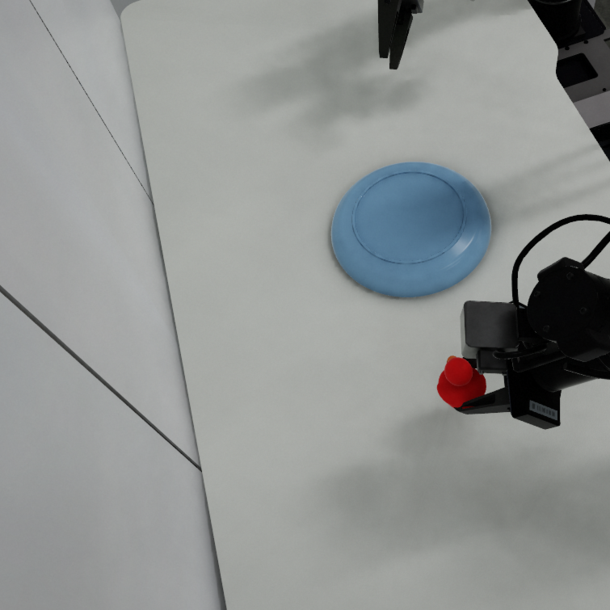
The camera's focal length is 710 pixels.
Depth-wise, of the red duck near (459, 381) and the blue plate near (428, 254), the nearer is the red duck.
Going straight from the red duck near (459, 381) to the point at (68, 557) covers 0.39 m.
The distance from the camera to the point at (274, 531) is 0.74 m.
A string stretched from the blue plate near (428, 254) to the point at (512, 21) would measure 0.42 m.
The 3D distance between the point at (10, 475) and the point at (186, 536) comes to 0.32 m.
The camera is separated from the point at (10, 475) by 0.39 m.
